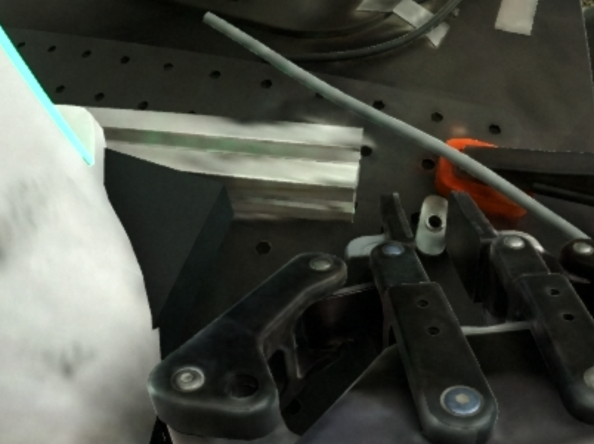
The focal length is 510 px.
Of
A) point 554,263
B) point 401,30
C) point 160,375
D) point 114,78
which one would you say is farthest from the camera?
point 401,30

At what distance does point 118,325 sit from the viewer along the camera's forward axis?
0.381 feet

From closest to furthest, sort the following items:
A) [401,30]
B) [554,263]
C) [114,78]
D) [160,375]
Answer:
[160,375]
[554,263]
[114,78]
[401,30]

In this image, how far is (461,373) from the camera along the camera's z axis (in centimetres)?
7.9

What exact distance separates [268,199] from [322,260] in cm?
6.2

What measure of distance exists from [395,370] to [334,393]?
0.070 metres

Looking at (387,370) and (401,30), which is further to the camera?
(401,30)

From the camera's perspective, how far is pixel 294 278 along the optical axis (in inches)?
4.63

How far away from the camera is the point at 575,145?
20.8 cm

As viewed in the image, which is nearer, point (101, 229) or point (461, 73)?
point (101, 229)

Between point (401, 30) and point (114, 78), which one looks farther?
point (401, 30)

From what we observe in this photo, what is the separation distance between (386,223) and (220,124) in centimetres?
7.1

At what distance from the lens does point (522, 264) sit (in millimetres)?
115

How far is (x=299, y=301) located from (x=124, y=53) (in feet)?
0.601

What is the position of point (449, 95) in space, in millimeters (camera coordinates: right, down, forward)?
(72, -59, 227)

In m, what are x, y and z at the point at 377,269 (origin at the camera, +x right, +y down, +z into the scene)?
(0.019, 0.011, 0.120)

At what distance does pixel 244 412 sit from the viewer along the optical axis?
0.267 ft

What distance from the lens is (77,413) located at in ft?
0.316

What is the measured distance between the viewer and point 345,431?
7.8 cm

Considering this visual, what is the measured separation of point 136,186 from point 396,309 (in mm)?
92

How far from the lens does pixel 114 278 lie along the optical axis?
122mm

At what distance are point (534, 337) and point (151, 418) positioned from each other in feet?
0.299

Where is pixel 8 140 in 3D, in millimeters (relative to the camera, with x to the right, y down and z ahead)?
(-60, -15, 94)
